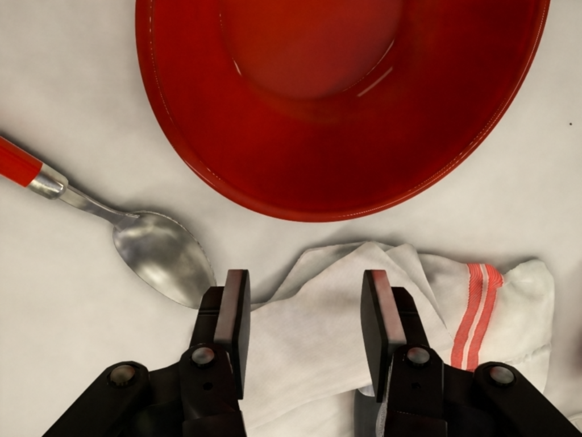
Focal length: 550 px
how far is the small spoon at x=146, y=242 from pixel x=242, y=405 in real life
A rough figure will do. About 0.14 metres.
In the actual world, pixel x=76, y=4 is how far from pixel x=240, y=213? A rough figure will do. About 0.13 metres.
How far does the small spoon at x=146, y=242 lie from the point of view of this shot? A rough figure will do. About 0.29 metres.
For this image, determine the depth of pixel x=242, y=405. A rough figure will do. About 0.35 metres.
